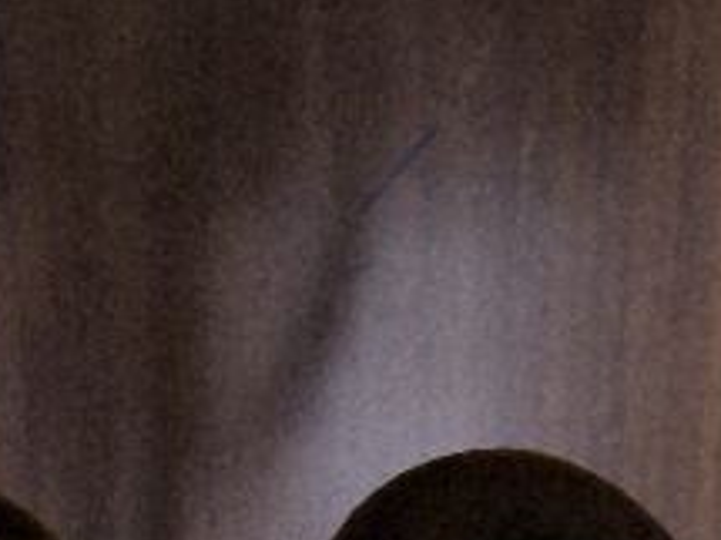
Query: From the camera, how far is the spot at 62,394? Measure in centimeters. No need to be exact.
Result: ~17 centimeters.
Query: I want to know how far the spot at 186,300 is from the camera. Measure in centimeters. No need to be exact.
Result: ~17 centimeters.
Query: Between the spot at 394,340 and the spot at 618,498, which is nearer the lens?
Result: The spot at 618,498.
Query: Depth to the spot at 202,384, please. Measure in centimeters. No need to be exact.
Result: ~18 centimeters.
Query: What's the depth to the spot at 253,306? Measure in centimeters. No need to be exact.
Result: ~18 centimeters.
